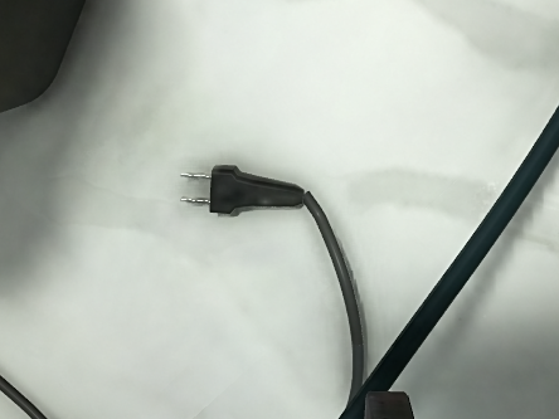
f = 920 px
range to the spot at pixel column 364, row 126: 44.2 cm
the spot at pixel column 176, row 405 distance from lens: 49.9 cm
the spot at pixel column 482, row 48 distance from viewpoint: 42.3 cm
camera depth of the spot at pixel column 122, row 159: 46.8 cm
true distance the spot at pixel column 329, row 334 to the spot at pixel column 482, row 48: 16.2 cm
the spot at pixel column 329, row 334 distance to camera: 47.3 cm
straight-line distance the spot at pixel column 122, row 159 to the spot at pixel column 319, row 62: 11.2 cm
